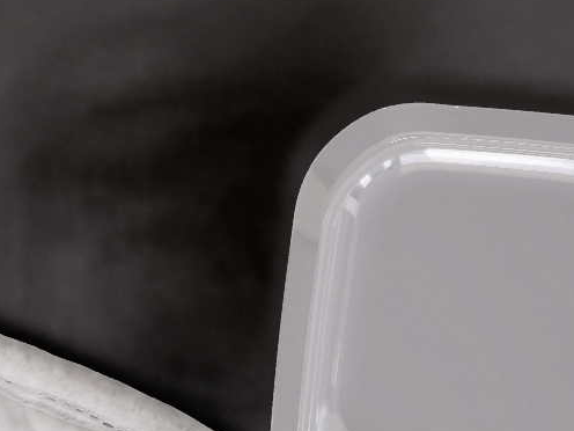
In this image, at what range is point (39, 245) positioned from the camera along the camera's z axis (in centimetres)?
32.7

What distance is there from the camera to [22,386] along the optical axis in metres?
0.322

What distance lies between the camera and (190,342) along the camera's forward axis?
0.332 m

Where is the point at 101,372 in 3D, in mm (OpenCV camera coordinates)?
(-40, 34, 333)

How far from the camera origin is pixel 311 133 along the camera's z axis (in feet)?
1.064

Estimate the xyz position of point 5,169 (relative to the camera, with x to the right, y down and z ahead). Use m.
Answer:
(-0.059, -0.010, 0.324)

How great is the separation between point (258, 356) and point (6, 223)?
0.198 feet

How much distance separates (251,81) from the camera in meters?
0.322

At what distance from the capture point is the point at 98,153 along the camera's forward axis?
1.062ft

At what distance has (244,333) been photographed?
332 mm

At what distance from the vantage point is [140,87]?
0.321 metres

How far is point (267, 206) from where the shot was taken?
0.327m

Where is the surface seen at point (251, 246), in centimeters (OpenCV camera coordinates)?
(-0.7, 0.6, 32.9)
